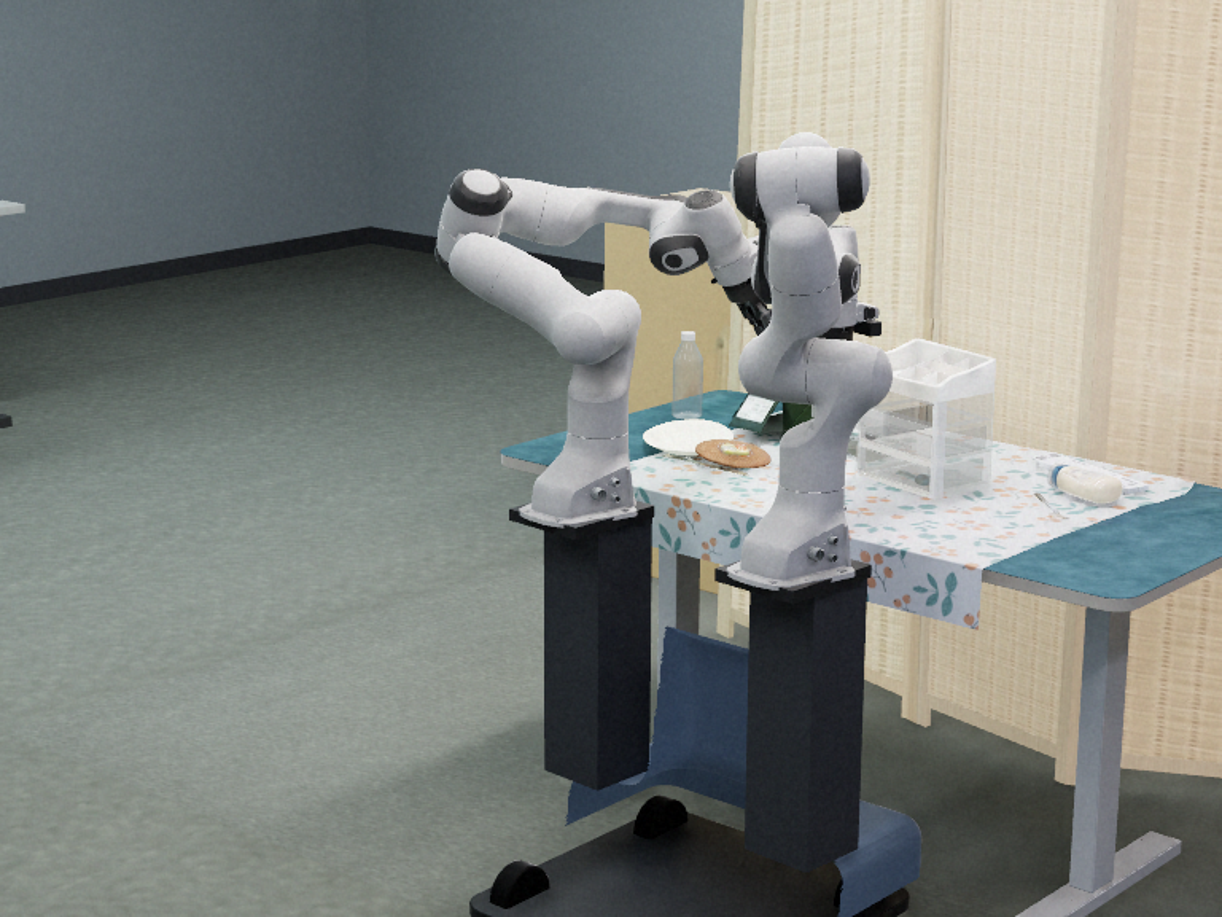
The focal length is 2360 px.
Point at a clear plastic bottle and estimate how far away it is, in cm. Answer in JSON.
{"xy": [692, 360], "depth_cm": 495.7}
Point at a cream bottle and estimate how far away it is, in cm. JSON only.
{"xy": [1060, 478], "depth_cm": 443.3}
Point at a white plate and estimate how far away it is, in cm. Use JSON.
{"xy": [670, 432], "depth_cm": 485.0}
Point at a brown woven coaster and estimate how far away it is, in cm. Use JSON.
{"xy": [762, 456], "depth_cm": 466.1}
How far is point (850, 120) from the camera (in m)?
5.177
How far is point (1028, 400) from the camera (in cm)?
485.2
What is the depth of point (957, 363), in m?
4.457
